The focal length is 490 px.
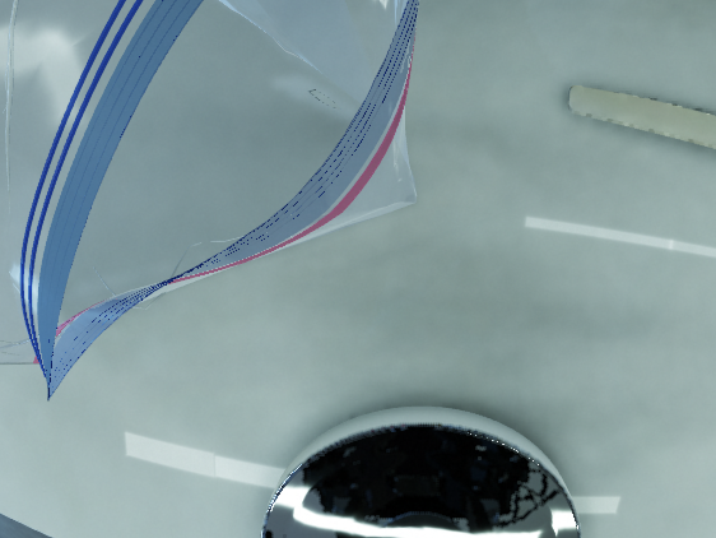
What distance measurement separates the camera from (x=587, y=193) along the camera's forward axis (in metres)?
0.160

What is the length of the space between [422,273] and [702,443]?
0.140 m

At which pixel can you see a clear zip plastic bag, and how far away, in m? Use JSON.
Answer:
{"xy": [49, 202], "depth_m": 0.100}

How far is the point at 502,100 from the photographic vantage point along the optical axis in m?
0.162

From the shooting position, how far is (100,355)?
7.40 inches

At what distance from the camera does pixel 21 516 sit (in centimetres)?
20.4

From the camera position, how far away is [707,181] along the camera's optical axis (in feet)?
0.501

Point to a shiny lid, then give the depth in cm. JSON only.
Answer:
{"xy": [384, 501], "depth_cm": 15.8}

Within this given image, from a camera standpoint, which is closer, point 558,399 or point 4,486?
point 558,399

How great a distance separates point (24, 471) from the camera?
20.0 cm

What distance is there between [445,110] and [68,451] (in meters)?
0.224

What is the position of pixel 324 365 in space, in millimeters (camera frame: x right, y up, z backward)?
(-13, -35, -175)

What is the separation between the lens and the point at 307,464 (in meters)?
0.163

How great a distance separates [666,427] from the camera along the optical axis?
6.31 inches

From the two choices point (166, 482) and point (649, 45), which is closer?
point (649, 45)

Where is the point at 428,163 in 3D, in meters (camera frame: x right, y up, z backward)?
(0.024, 0.037, -0.166)

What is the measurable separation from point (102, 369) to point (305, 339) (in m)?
0.094

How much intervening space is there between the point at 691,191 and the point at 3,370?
1.046ft
